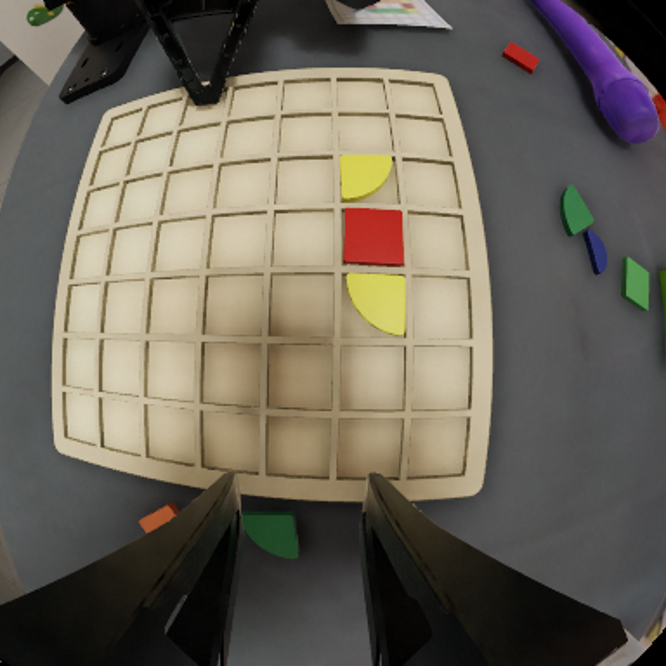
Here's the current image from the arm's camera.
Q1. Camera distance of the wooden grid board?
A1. around 0.142 m

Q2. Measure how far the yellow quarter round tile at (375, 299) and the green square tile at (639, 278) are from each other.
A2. around 0.169 m

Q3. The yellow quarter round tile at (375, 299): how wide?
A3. around 0.022 m

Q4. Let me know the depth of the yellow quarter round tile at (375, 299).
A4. around 0.127 m

